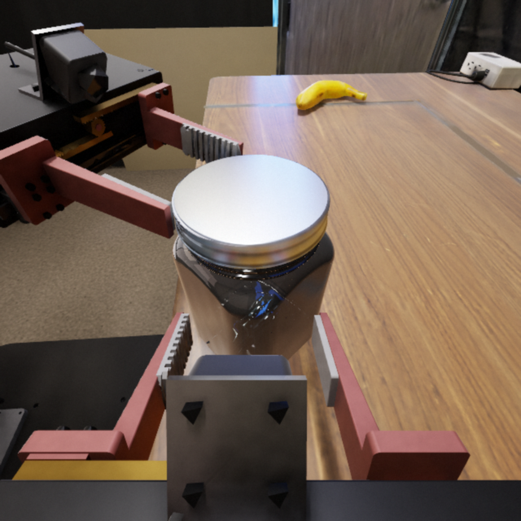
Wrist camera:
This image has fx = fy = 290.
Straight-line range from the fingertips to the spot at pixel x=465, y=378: 18 centimeters.
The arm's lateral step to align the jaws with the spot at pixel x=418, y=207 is 21 centimeters right.
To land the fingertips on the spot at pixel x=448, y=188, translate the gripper 26 centimeters right, 2 centimeters up and 28 centimeters forward.
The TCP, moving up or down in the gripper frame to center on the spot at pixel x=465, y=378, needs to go 8 centimeters down.
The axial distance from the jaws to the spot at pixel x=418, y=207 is 24 centimeters.
